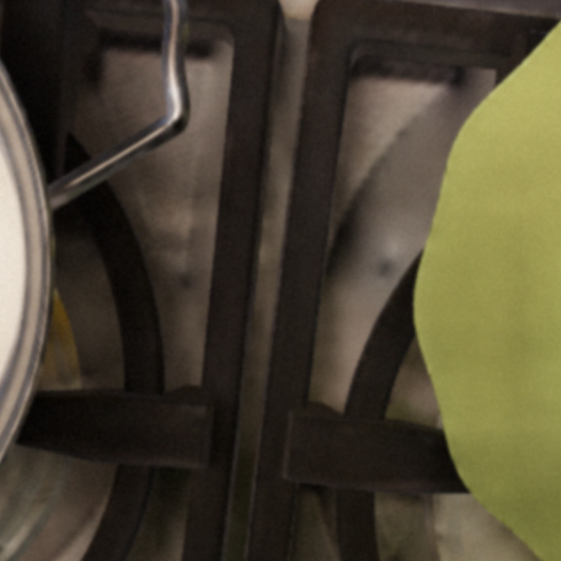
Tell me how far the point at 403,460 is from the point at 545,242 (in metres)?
0.038

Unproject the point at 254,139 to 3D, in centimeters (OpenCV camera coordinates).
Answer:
(-0.4, -2.1, 18.5)

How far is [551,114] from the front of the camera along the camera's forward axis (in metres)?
0.167

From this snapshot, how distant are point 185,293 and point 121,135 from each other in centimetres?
2.7

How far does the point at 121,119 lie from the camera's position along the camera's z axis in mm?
195

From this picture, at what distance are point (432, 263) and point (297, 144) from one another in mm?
33

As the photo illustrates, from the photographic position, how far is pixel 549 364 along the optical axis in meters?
0.170

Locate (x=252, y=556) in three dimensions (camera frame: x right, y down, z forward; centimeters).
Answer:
(-0.4, 4.3, 18.6)

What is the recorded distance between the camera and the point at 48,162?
0.176 metres

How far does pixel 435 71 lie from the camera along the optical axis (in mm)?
194

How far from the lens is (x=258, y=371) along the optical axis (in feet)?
0.642

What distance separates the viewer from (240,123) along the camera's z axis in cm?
18.5

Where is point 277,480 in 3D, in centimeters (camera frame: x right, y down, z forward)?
(0.0, 3.1, 18.6)

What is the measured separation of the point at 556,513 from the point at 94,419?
0.068 m

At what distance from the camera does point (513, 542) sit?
0.623 feet

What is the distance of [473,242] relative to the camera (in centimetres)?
16.7
